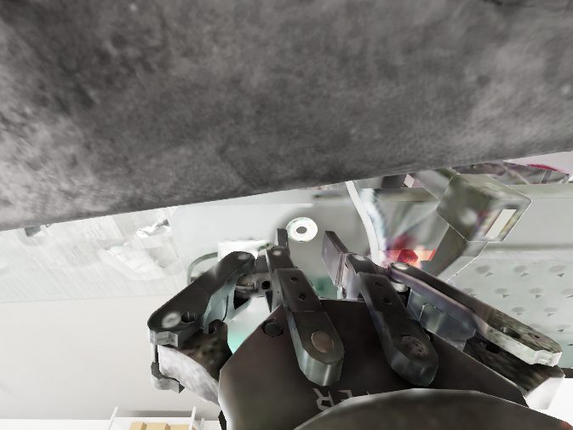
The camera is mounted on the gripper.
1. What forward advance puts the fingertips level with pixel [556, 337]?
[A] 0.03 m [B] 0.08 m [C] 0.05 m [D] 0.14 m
[A]
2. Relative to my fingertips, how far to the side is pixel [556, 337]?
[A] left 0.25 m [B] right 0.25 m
[B]
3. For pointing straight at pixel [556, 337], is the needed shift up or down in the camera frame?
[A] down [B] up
[A]
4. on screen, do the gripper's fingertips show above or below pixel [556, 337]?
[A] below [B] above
[B]
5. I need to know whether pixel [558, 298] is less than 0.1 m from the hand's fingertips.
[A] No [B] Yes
[A]
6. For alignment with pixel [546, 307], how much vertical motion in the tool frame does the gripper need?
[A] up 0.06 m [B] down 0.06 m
[B]
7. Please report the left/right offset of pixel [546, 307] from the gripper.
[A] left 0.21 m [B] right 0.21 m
[B]
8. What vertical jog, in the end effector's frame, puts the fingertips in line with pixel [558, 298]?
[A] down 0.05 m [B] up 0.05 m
[A]
